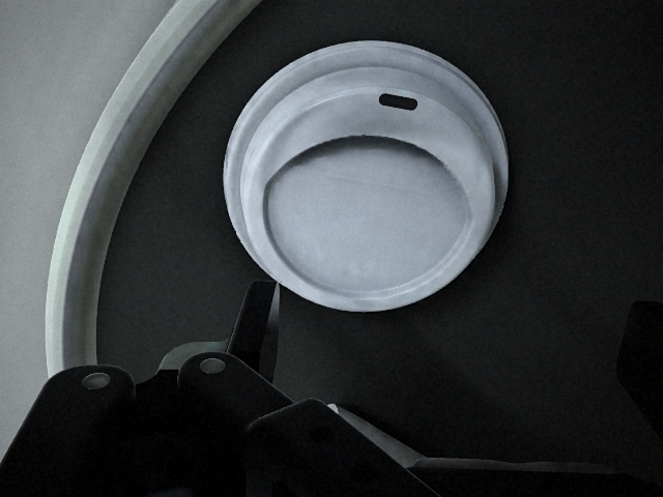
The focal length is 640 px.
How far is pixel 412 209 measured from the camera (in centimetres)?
19.4

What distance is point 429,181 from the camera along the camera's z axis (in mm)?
191

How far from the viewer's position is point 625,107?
195 mm

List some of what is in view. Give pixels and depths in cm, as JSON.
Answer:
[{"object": "white cup lid", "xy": [320, 189], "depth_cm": 19.0}]

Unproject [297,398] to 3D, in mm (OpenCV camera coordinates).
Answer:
(-14, 60, 256)

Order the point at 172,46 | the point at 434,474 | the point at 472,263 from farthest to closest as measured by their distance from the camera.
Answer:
the point at 472,263, the point at 172,46, the point at 434,474

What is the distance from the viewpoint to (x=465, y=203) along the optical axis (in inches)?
7.59

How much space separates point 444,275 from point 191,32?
105 mm

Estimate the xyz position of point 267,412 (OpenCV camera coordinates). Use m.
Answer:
(-0.010, 0.025, 0.099)

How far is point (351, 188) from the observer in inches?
7.49

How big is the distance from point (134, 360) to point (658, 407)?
182mm

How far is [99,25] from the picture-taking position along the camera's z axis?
0.20m

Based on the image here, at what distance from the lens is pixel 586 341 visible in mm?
242

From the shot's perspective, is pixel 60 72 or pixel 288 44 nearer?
pixel 288 44

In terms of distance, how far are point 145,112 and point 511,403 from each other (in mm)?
178

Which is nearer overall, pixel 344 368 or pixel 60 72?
pixel 60 72

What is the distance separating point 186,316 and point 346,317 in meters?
0.06

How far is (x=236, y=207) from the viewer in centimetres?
20.4
